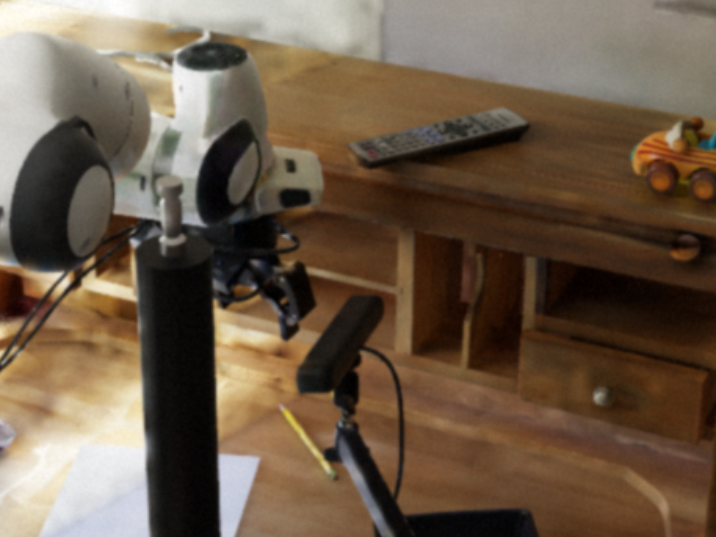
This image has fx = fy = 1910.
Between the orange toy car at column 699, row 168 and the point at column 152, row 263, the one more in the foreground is the point at column 152, row 263.
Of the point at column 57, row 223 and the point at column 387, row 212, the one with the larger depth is the point at column 387, row 212.
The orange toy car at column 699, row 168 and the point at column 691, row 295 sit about 0.24m from each other.
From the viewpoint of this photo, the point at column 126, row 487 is 2.18m away.
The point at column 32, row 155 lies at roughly 1.36m from the camera.
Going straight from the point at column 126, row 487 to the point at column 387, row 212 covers 0.47m.
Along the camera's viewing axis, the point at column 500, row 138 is 2.00m out.
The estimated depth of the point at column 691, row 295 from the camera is 2.07m.
